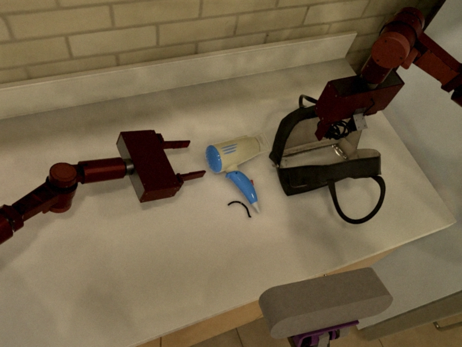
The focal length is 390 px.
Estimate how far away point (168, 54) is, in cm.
102.7
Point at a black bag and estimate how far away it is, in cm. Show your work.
Pixel: (319, 168)
Edge pixels: (275, 136), (385, 183)
Size in the image = sqrt((385 - 275)**2 + (183 - 136)**2) = 120 px
True size ~ 28.4 cm
Depth = focal length * true size / size in the image = 390 * 28.4 / 120 = 92.3 cm
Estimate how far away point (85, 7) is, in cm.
82.7
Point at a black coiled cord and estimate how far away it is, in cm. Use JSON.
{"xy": [332, 130], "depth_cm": 90.1}
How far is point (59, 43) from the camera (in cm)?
87.7
